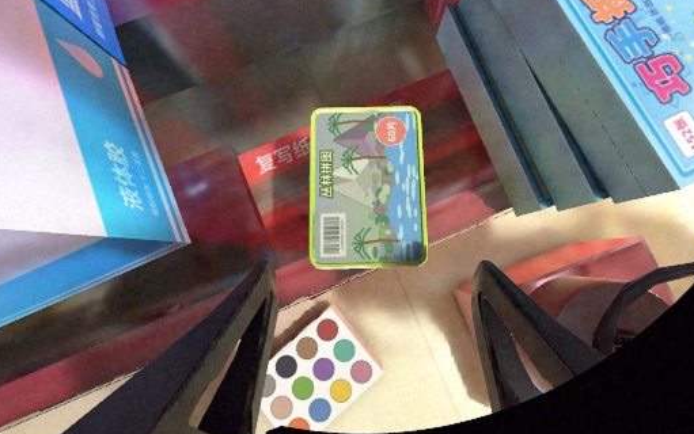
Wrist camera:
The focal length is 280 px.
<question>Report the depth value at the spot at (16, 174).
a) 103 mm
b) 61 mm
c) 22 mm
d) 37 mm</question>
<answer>a</answer>
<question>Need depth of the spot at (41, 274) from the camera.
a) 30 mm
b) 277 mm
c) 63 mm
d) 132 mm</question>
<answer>d</answer>
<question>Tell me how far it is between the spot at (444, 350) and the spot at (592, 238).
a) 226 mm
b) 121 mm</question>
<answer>a</answer>
